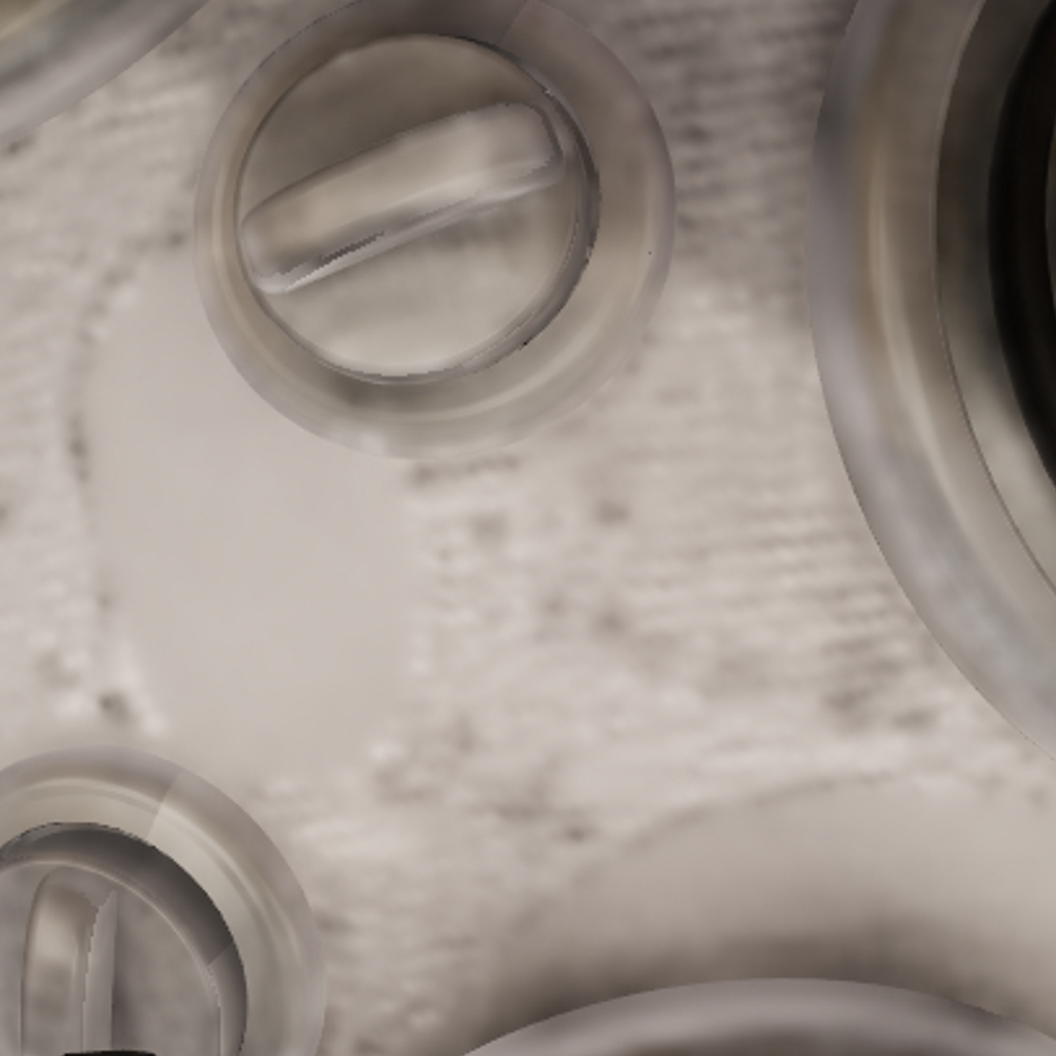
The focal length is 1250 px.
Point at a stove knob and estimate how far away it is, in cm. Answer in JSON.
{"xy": [478, 180], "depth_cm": 11.3}
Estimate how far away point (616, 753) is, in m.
0.136
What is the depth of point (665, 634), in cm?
13.5
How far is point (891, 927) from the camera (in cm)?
13.8
